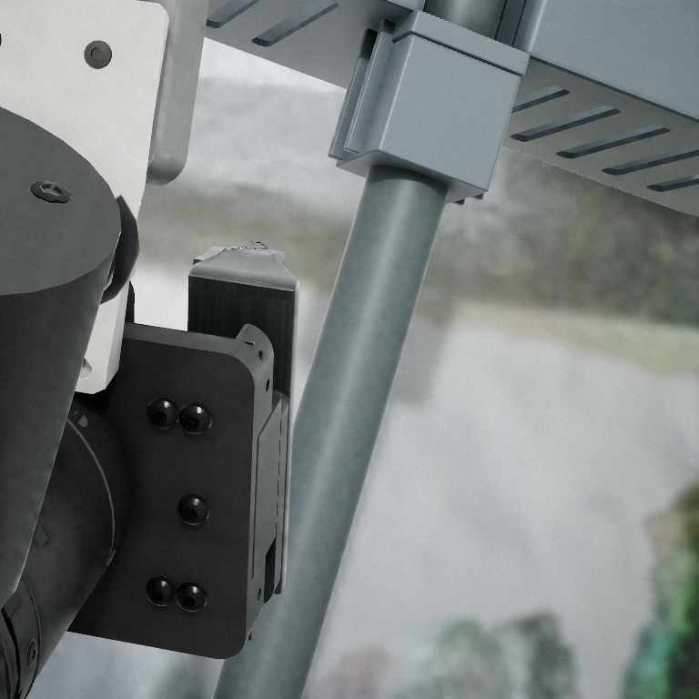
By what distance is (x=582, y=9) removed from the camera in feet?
1.92

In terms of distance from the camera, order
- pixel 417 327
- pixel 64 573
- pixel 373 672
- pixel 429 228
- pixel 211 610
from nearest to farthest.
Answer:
1. pixel 64 573
2. pixel 211 610
3. pixel 429 228
4. pixel 373 672
5. pixel 417 327

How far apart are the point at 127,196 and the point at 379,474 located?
1.070 ft

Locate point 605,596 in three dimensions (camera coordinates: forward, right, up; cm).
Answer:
(65.9, 7.9, -7.6)

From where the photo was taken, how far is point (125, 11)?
363 millimetres

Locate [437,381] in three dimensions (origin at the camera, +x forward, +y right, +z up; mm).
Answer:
(694, 29, -11)

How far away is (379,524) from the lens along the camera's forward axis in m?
0.67

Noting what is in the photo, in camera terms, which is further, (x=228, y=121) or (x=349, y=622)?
(x=228, y=121)

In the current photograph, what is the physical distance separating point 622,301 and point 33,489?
441mm

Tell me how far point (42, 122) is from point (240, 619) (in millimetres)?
100

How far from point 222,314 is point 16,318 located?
0.14 meters

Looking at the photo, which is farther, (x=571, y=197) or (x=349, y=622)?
(x=571, y=197)

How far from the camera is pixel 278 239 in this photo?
0.72 meters

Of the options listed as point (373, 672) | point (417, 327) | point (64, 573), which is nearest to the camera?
point (64, 573)

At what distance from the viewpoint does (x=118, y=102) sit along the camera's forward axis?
1.192ft

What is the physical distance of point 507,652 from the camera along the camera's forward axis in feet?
2.14

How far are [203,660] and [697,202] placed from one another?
216mm

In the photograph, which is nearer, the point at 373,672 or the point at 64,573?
the point at 64,573

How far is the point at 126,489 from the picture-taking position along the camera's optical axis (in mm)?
386

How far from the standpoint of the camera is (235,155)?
73.6 centimetres

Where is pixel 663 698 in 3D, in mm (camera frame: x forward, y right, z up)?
(644, 95, -105)

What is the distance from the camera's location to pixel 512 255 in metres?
0.72

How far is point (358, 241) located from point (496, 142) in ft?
0.15
